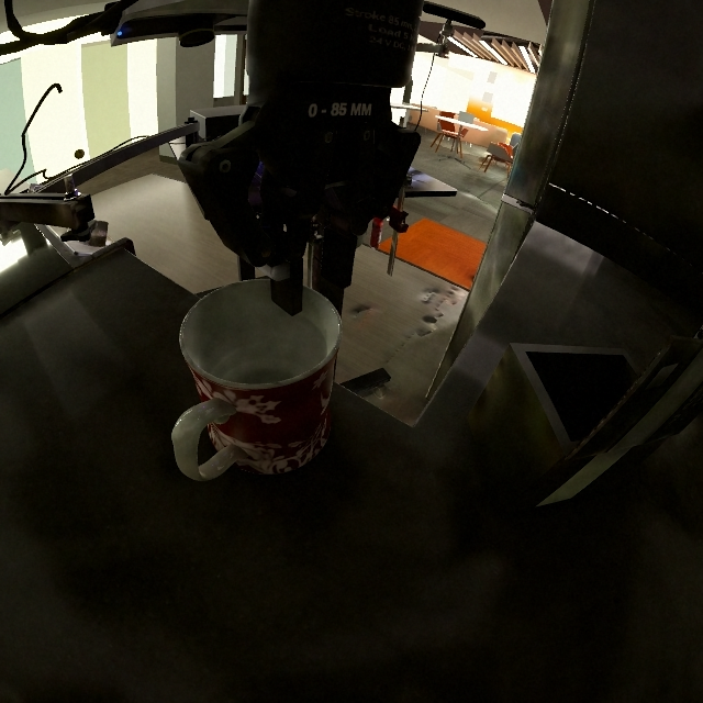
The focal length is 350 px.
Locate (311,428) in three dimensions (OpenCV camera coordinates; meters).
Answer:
(-0.025, 0.048, 0.210)

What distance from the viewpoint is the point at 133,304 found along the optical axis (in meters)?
0.326

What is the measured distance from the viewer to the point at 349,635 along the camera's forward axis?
5.91 inches

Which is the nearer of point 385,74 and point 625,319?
point 385,74

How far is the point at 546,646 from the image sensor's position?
0.141 meters

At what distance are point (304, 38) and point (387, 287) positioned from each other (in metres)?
1.927

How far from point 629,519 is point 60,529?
1.442 ft

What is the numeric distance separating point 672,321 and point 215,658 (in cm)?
83.7

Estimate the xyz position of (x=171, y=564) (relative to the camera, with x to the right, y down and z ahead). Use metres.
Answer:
(-0.108, 0.128, 0.163)

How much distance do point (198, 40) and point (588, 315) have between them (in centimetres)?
54.0

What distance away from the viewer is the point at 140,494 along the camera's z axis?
19.1cm

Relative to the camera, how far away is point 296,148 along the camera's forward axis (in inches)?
4.99

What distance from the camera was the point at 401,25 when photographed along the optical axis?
88 millimetres

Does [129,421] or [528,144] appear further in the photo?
[528,144]

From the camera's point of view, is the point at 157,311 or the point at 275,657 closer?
the point at 275,657

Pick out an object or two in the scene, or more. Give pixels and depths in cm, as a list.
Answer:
- dark panel [571, 38]: 42.9 cm
- dark box [540, 425]: 17.8 cm
- red cup [271, 421]: 18.0 cm

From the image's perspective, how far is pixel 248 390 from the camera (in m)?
0.156

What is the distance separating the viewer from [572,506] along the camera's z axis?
218mm
